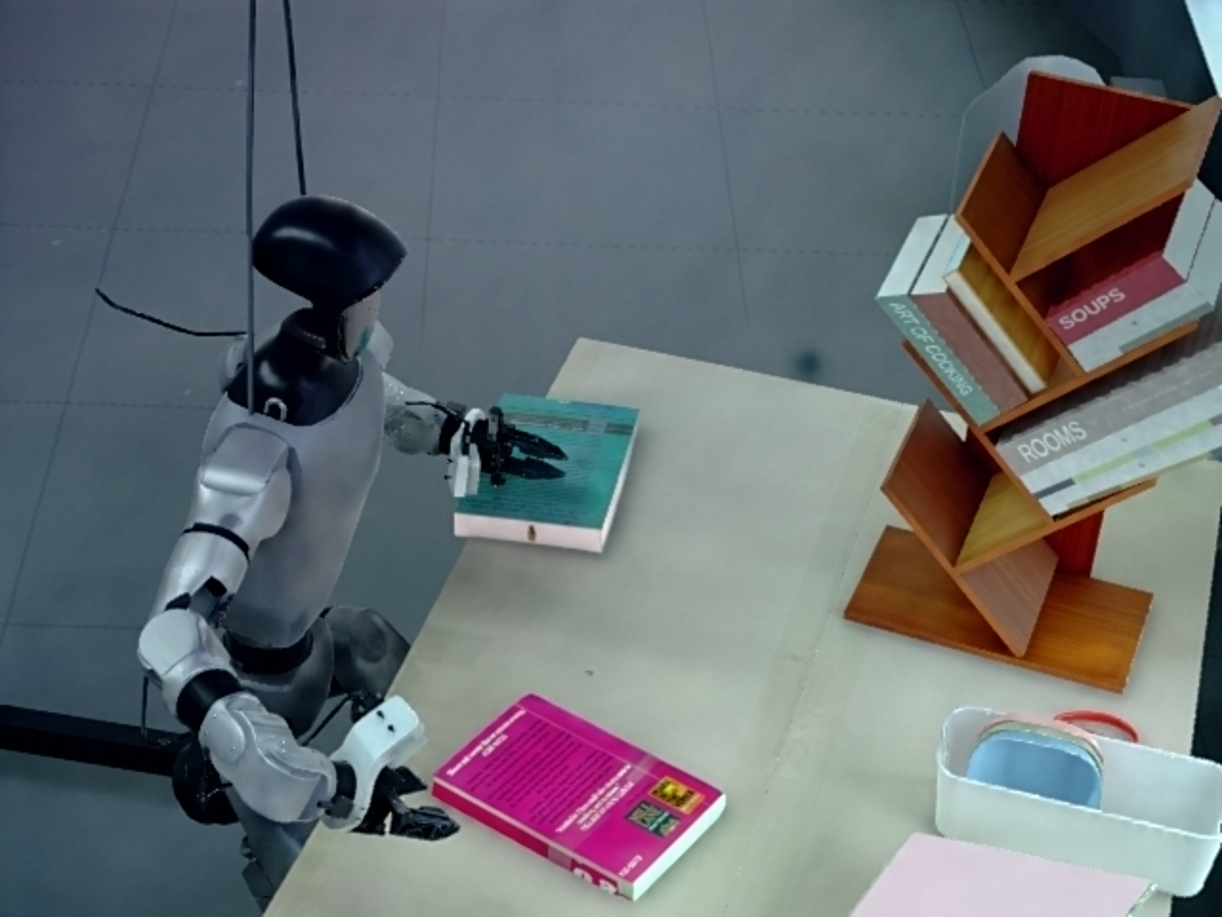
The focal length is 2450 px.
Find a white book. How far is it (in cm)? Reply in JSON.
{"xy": [1150, 465], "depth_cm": 238.0}
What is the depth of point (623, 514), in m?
2.767
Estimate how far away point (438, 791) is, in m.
2.366
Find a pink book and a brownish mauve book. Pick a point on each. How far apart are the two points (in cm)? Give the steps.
Pink book: at (564, 765), depth ~ 238.2 cm
Brownish mauve book: at (940, 295), depth ~ 235.5 cm
Difference in the image plane ~ 58.1 cm
Depth difference = 238.2 - 235.5 = 2.7 cm
Distance = sqrt(difference in the image plane**2 + depth difference**2) = sqrt(58.1**2 + 2.7**2) = 58.2 cm
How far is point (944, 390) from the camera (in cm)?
241.6
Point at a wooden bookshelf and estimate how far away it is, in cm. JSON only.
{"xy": [961, 595], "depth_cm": 265.8}
